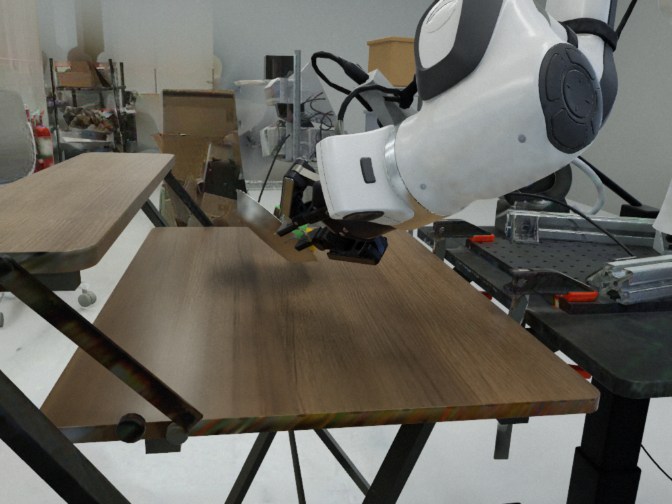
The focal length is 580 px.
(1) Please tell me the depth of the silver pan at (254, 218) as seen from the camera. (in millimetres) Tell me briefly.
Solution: Around 684 mm.
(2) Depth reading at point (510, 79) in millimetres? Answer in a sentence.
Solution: The depth is 371 mm.
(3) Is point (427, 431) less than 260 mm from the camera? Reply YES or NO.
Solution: NO
